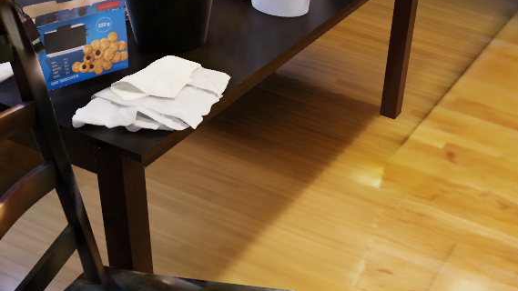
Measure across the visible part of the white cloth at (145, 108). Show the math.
Physical size ~ 31.8 cm
Endpoints: (73, 125), (223, 92)
Size in the image = sqrt((223 - 73)**2 + (125 - 92)**2) = 154 px
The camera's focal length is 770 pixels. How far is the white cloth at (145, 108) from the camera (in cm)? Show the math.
Depth = focal length * physical size / size in the image = 770 * 31.8 / 154 = 159.0 cm
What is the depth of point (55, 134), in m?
1.50
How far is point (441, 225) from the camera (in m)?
2.68
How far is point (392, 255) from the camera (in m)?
2.52
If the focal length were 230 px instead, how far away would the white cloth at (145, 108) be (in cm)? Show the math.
Depth = focal length * physical size / size in the image = 230 * 31.8 / 154 = 47.5 cm
